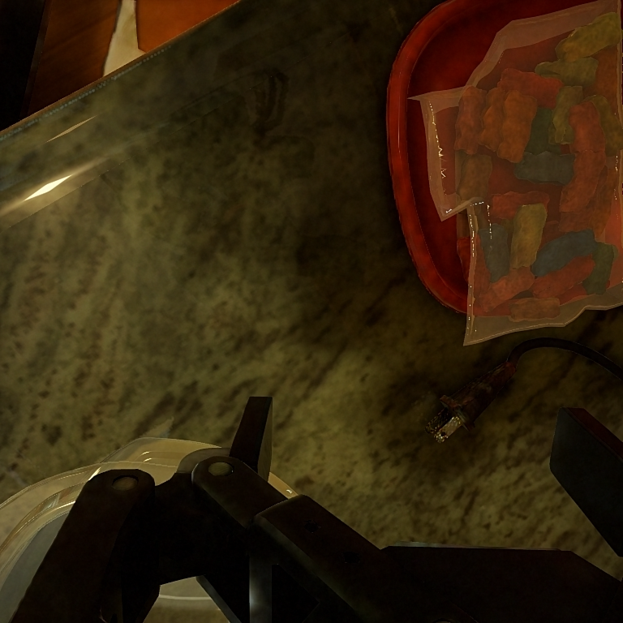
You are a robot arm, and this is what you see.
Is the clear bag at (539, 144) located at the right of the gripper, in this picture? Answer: Yes.
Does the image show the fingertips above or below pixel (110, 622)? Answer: Above.
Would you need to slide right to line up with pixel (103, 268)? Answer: No.
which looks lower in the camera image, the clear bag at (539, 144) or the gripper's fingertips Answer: The gripper's fingertips.
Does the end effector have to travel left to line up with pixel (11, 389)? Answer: Yes.
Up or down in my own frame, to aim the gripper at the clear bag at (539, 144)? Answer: Up.
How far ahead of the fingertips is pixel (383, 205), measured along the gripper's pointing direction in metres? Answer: 0.107 m.
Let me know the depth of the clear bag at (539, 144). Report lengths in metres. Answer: 0.232 m.
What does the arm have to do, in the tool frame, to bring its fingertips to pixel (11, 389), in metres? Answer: 0.178 m left / 0.027 m down / 0.077 m forward.
